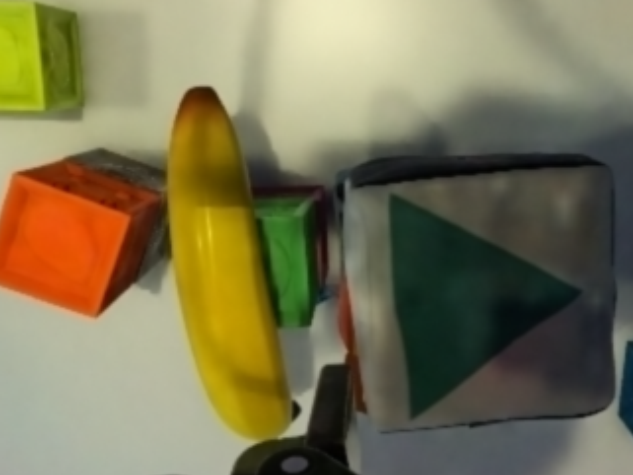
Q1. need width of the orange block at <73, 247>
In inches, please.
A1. 2.9 inches

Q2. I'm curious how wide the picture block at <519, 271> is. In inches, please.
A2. 3.1 inches

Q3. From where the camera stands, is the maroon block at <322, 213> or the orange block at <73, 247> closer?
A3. The orange block

